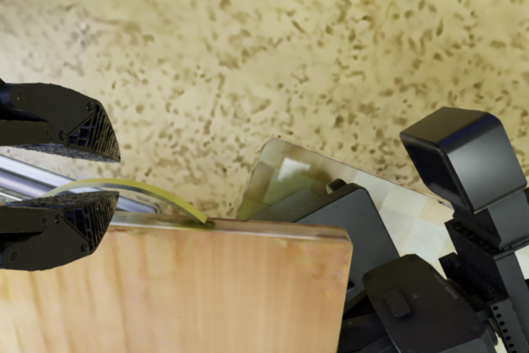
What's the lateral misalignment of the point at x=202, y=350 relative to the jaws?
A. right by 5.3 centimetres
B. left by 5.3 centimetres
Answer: A
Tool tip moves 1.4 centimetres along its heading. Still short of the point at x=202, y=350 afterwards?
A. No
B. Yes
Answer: B
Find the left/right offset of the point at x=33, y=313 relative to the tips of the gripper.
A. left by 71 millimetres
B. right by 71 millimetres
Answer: A
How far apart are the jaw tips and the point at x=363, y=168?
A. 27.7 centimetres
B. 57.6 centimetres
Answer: A
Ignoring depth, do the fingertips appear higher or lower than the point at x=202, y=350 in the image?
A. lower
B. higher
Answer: B
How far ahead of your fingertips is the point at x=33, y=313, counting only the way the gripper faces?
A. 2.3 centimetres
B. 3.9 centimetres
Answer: A
